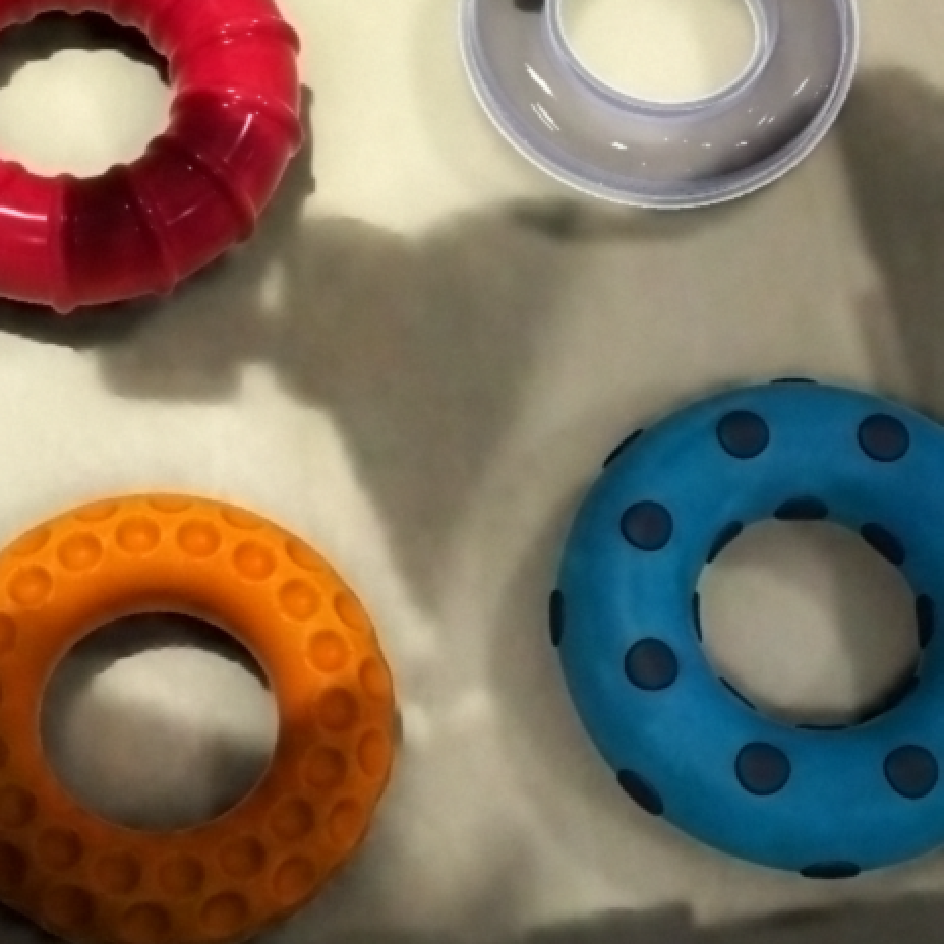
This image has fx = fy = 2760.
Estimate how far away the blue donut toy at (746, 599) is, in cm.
53.6
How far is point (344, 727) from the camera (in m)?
0.505
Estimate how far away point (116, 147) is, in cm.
57.4
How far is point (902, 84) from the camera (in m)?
0.589
